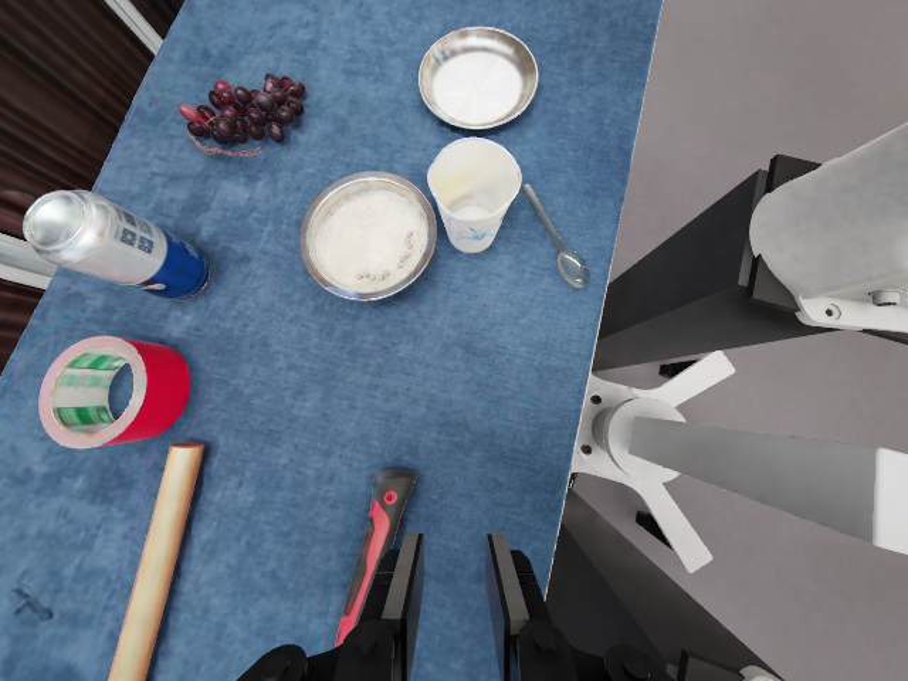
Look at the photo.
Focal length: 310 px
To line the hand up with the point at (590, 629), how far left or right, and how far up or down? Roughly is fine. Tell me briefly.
Move the gripper 17 cm to the right and 28 cm down.
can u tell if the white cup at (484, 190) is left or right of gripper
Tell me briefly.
Right, as far as I can tell.
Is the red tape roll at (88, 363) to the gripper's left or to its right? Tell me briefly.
Left, I think.
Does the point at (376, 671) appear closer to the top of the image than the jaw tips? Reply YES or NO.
NO.
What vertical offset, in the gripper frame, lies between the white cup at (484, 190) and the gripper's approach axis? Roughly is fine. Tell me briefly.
23 cm up in the wrist view.
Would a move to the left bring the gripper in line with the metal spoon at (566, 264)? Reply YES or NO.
NO.
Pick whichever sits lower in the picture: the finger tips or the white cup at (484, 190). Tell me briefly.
The finger tips are lower in the picture.
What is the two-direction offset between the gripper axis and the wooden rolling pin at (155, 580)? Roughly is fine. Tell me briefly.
Just 26 cm to the left and 13 cm down.
